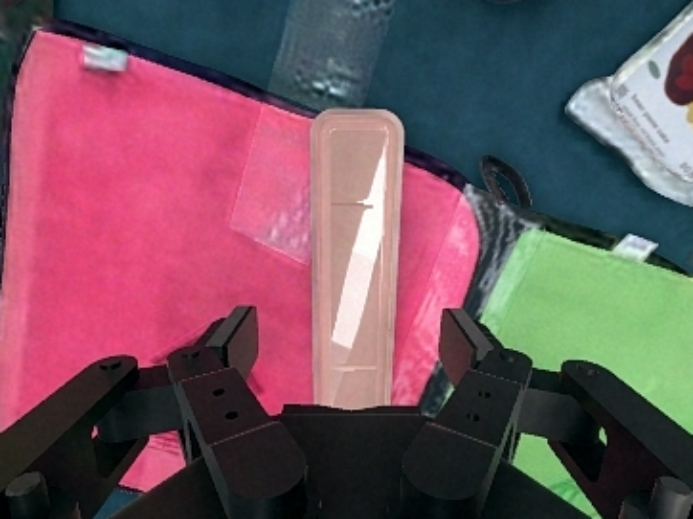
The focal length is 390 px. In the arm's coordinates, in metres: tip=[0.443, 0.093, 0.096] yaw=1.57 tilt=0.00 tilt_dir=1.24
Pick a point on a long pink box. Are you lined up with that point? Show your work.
Long pink box: pixel (364, 284)
Spot straight below the gripper: (348, 277)
Error right in the image: about 0.010 m
Error up in the image: about -0.004 m
Image right, in the arm's axes = (cos(yaw), sin(yaw)) = (cos(1.57), sin(1.57)) = (0.001, 1.000)
Image up, in the arm's axes = (-sin(yaw), cos(yaw)) = (-1.000, 0.001)
Move = error right * image right + error up * image up = 0.010 * (0.001, 1.000) + (-0.004) * (-1.000, 0.001) = (0.004, 0.010) m
Target = tip + move = (0.443, 0.093) + (0.004, 0.010) = (0.447, 0.103) m
Distance to move = sqrt(0.004^2 + 0.010^2) = 0.011 m
Lined up (within 0.02 m)? 0.011 < 0.02, so yes
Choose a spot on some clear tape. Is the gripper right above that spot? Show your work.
Clear tape: pixel (332, 45)
Spot straight below the gripper: (348, 277)
Error right in the image: about -0.009 m
Error up in the image: about 0.125 m
Image right, in the arm's axes = (cos(yaw), sin(yaw)) = (cos(1.57), sin(1.57)) = (0.001, 1.000)
Image up, in the arm's axes = (-sin(yaw), cos(yaw)) = (-1.000, 0.001)
Move = error right * image right + error up * image up = -0.009 * (0.001, 1.000) + 0.125 * (-1.000, 0.001) = (-0.125, -0.009) m
Target = tip + move = (0.443, 0.093) + (-0.125, -0.009) = (0.318, 0.084) m
Distance to move = sqrt((-0.125)^2 + (-0.009)^2) = 0.125 m
Lined up (within 0.02 m)? 0.125 >= 0.02, so no
